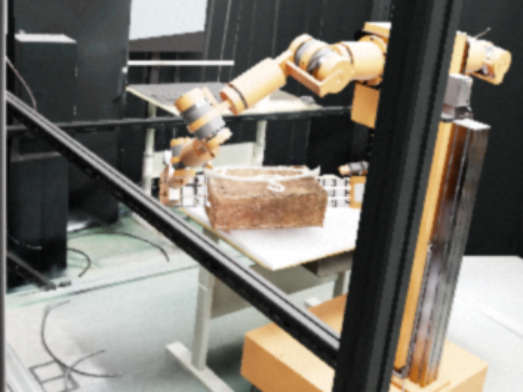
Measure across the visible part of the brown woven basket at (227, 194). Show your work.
Real span ~ 16.3 cm
Edge pixels: (264, 181), (264, 228)
Span in pixels = 228 - 181 = 47 px
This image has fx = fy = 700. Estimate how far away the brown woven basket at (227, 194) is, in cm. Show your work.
Depth = focal length * real span / span in pixels = 700 * 16.3 / 47 = 242.8 cm
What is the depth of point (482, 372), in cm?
236.6
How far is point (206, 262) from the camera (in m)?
1.394
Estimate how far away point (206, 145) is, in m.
1.707
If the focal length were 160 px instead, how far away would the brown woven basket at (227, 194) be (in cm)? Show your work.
Depth = focal length * real span / span in pixels = 160 * 16.3 / 47 = 55.5 cm
